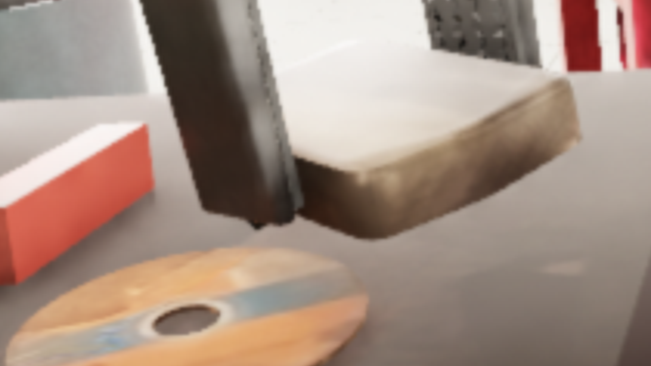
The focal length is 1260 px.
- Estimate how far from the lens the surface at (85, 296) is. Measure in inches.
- It's roughly 13.4in from the lens.
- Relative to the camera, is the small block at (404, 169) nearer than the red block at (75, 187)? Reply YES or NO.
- YES.
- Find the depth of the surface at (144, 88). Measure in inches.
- It's about 38.1in away.
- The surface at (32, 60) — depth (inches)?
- Looks like 34.8in.
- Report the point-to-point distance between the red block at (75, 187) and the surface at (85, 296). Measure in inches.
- Around 2.1in, point to point.
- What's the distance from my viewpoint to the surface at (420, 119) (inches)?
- I'd say 9.2in.
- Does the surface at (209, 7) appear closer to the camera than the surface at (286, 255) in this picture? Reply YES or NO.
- YES.
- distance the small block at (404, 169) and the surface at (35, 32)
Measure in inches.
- Somewhere around 27.7in.
